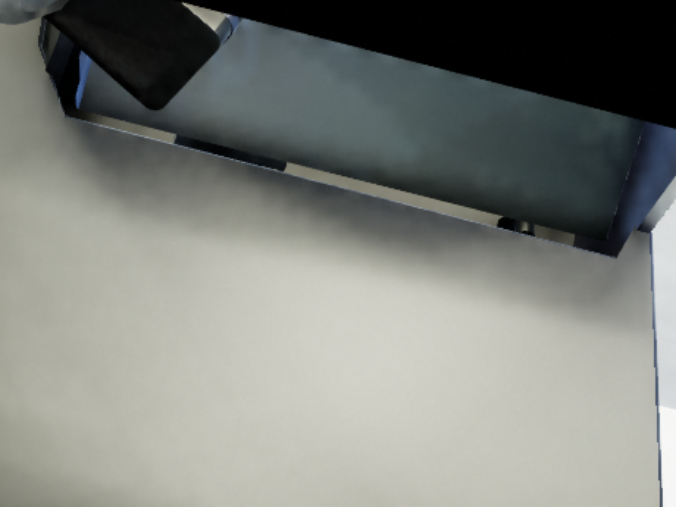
From the lens, point [227, 338] is about 59.3 centimeters away.
The actual distance between point [74, 241] and point [523, 38] is close to 39.1 centimeters.
The vector from point [642, 359] to point [637, 228] has a length of 3.4 centimeters.
